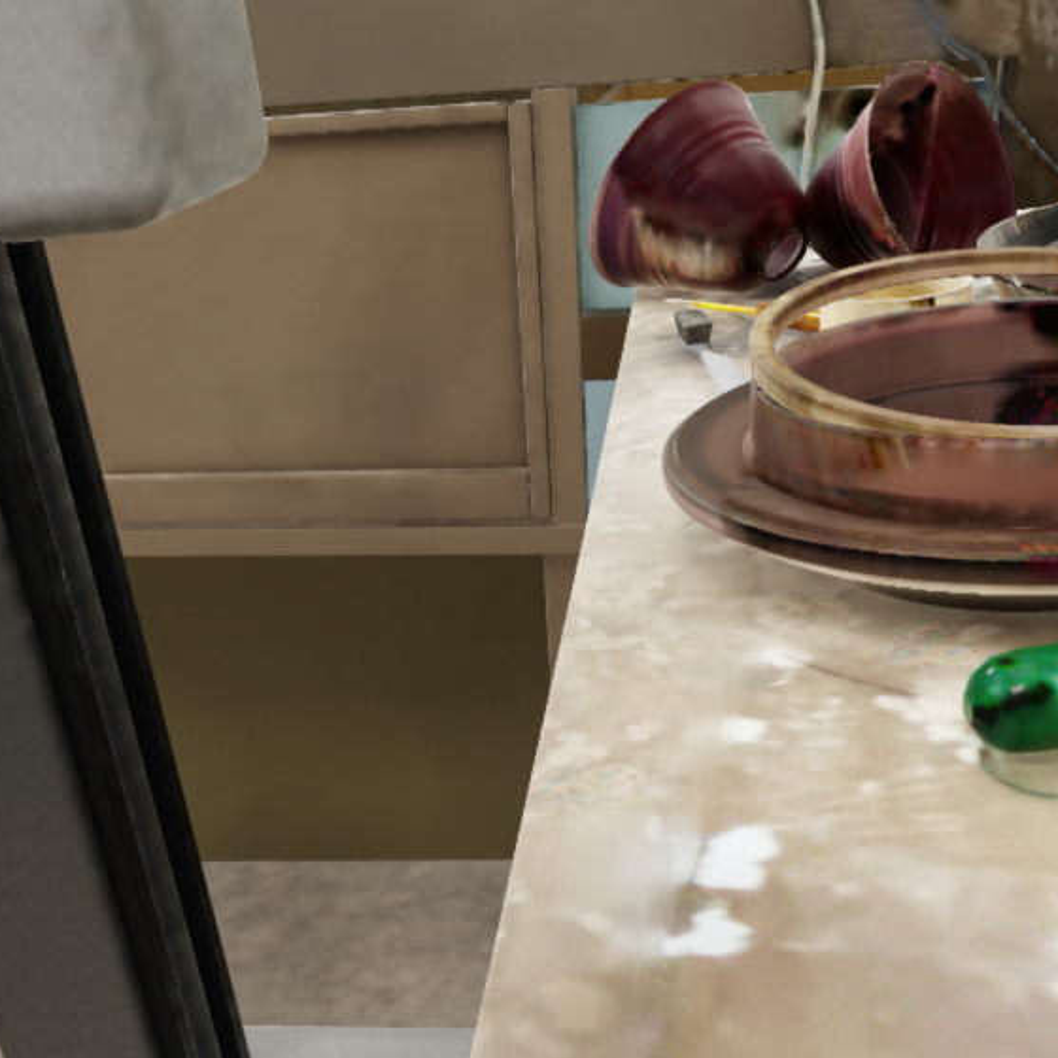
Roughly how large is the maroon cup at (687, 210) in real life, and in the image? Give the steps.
Physical size ~ 10.8 cm
Edge pixels: (595, 266), (780, 155)
Size in the image = sqrt((780 - 595)**2 + (266 - 155)**2) = 216 px
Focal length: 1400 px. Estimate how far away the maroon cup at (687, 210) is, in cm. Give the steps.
Depth = focal length * physical size / size in the image = 1400 * 10.8 / 216 = 70.0 cm
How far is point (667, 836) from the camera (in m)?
0.29
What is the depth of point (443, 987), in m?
1.49
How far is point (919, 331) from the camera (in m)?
0.45
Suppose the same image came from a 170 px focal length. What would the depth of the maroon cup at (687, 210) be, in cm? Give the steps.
Depth = focal length * physical size / size in the image = 170 * 10.8 / 216 = 8.5 cm
